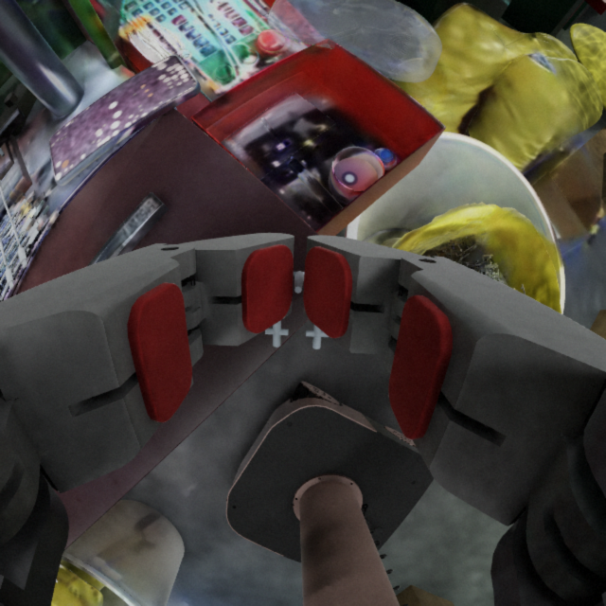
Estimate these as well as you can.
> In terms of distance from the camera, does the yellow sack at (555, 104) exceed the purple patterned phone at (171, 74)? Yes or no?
Yes.
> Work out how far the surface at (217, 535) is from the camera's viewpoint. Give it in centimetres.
90.5
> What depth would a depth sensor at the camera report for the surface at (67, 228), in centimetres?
21.1
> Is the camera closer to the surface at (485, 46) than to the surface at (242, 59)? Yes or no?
No.
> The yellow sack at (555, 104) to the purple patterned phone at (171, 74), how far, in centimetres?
139.8
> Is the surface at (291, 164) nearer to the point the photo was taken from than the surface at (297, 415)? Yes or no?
Yes.
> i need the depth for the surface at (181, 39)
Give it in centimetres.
24.4
